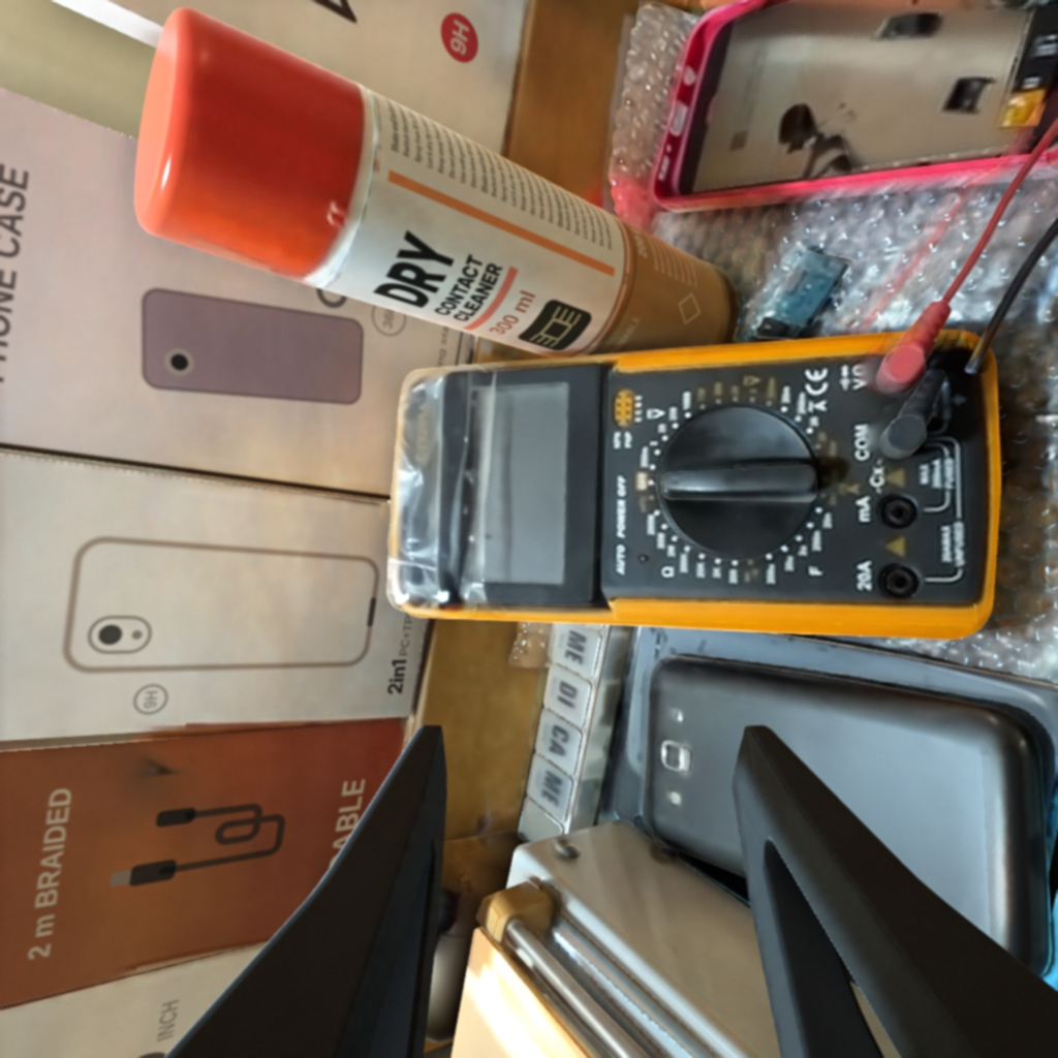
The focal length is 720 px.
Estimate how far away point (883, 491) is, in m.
0.197
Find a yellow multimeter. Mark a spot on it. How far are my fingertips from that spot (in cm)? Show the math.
Where the fingertips would meet: pixel (591, 751), depth: about 10.7 cm
Yellow multimeter: pixel (638, 515), depth: about 22.1 cm
Ahead = object depth - fingertip depth = 22.1 - 10.7 = 11.4 cm
Right of the fingertips: about 2.4 cm
Down from the fingertips: about -3.8 cm
Distance = sqrt(ahead^2 + right^2 + down^2) = sqrt(11.4^2 + 2.4^2 + (-3.8)^2) = 12.3 cm
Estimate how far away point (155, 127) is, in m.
0.178
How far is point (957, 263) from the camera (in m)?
0.221
